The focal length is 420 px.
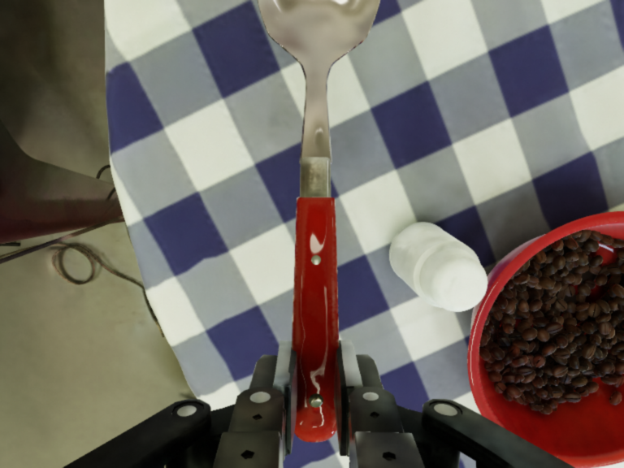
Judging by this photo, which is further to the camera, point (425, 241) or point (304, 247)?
point (425, 241)

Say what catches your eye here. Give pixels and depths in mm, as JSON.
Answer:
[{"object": "red handled spoon", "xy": [329, 31], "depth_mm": 141}, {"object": "white container", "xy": [448, 263], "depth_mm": 215}]

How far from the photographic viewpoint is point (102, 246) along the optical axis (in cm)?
102.0

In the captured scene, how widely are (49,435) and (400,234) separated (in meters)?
1.259

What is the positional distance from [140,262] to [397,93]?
7.85 inches

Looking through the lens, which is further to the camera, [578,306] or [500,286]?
[578,306]

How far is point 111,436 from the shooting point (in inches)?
44.30

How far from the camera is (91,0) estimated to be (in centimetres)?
91.0

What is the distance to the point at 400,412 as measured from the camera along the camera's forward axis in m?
0.112

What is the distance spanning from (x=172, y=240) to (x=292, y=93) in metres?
0.123

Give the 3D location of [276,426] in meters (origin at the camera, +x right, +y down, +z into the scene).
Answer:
(-0.008, 0.045, 0.098)

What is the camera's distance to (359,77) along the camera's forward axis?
0.260 metres

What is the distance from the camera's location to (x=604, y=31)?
0.858 ft

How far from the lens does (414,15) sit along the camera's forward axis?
0.834 ft

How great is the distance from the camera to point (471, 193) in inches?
10.96

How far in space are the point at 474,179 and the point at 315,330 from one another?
18.6 cm

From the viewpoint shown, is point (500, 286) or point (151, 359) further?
point (151, 359)

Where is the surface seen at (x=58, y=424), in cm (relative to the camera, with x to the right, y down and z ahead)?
(-67.6, 50.9, 111.0)
